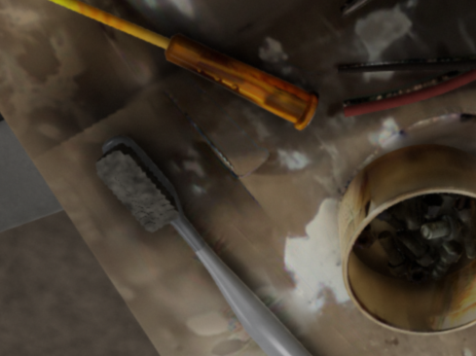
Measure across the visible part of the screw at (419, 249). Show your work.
True span ≈ 1.6 cm
Opposite edges: (400, 230), (432, 261)
Span in pixels = √((432 - 400)² + (261 - 230)²) = 45 px
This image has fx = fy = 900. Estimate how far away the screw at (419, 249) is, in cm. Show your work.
Distance from the camera = focal length × true span / span in pixels = 900 × 1.6 / 45 = 32.0 cm
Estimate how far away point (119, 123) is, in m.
0.303
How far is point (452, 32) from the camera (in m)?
0.285
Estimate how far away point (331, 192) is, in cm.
31.7
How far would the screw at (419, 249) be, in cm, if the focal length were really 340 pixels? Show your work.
Distance from the camera = focal length × true span / span in pixels = 340 × 1.6 / 45 = 12.1 cm
